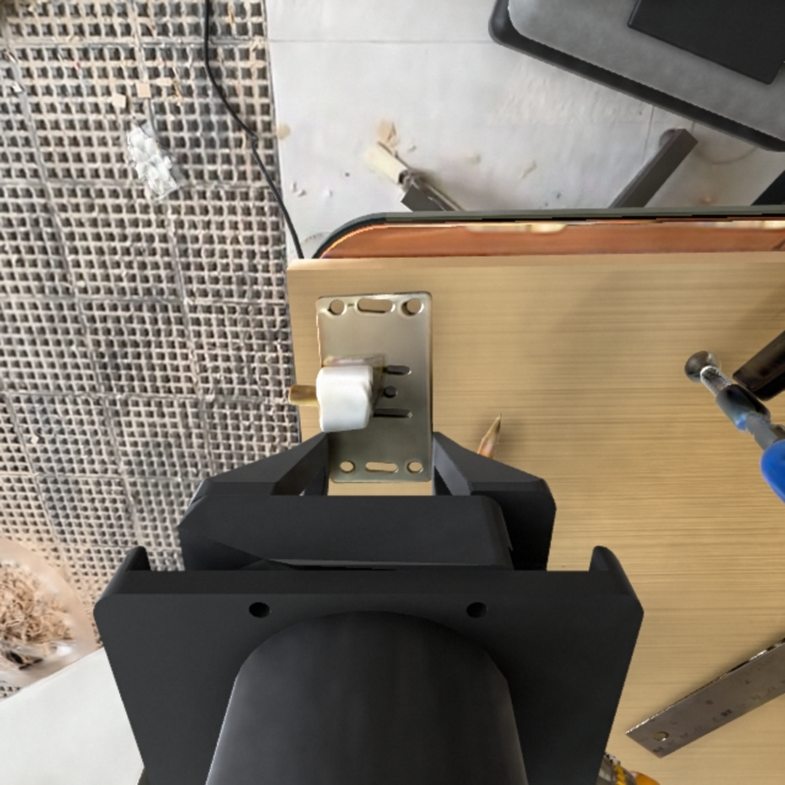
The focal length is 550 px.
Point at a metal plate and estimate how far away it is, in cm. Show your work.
Position in the image: (367, 363)
Edge pixels: (291, 386), (432, 386)
Apparent size = 432 − 291 = 141 px
Real size ≈ 4.8 cm
Distance from the camera = focal length × real size ÷ apparent size = 550 × 4.8 ÷ 141 = 18.7 cm
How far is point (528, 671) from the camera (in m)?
0.109
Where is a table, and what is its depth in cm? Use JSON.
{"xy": [688, 232], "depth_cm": 22.6}
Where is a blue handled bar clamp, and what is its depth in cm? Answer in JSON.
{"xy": [767, 375], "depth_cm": 19.8}
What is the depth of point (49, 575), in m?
1.372
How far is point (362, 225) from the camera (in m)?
0.226
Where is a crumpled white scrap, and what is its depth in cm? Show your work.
Position in the image: (158, 164)
Edge pixels: (135, 161), (166, 151)
Apparent size = √((166 − 135)² + (161 − 151)²) = 33 px
Real size ≈ 5.3 cm
Distance from the camera = focal length × real size ÷ apparent size = 550 × 5.3 ÷ 33 = 88.3 cm
